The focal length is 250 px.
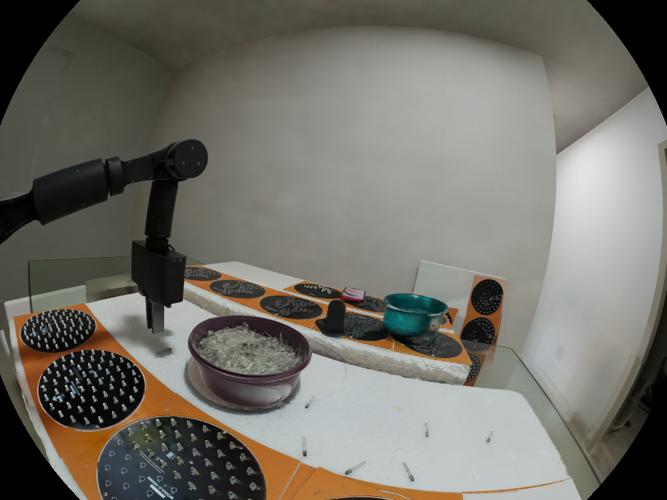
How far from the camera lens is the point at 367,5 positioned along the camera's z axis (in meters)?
1.018

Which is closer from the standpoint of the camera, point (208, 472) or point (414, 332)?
point (208, 472)

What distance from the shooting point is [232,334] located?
0.375 meters

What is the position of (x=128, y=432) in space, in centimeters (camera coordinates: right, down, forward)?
(-24.2, 21.5, 15.7)

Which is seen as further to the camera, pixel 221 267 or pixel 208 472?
pixel 221 267

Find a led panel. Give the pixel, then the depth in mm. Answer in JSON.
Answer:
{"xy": [232, 287], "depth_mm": 747}

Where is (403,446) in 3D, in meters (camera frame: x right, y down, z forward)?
(0.096, 0.270, 0.251)

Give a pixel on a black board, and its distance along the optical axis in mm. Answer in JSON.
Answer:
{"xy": [106, 392], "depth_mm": 189}

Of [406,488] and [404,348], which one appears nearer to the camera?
[406,488]

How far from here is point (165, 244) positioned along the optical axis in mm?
335

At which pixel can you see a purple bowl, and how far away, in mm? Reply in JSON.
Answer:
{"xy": [269, 385], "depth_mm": 280}

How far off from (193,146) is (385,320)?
0.561m

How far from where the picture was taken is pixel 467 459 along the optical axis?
0.215 m

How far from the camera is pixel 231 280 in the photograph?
824 millimetres

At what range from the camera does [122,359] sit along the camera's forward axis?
26.9cm

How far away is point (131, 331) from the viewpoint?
0.360 m

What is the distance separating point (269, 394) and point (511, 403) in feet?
1.526

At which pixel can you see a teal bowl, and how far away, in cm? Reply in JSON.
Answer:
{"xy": [410, 314], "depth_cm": 54.2}

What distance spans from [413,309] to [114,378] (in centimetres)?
73.2

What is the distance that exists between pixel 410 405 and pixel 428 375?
15.7 cm

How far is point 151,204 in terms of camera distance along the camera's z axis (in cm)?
30.7
